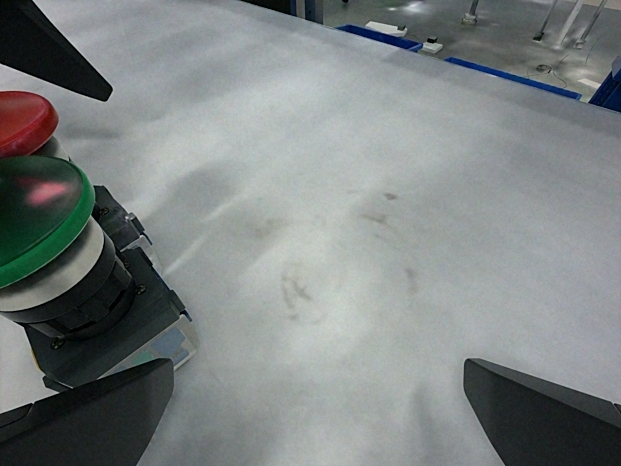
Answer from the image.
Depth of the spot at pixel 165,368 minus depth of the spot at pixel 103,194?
-4.2 centimeters, approximately.

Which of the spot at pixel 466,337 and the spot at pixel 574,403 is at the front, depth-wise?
Pretty sure it's the spot at pixel 574,403.

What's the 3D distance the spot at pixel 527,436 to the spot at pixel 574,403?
Looks like 1.4 centimeters.

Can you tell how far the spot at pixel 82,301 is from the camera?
It's 7.9 centimeters away.

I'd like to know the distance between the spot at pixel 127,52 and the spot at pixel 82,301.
~34.0 centimeters

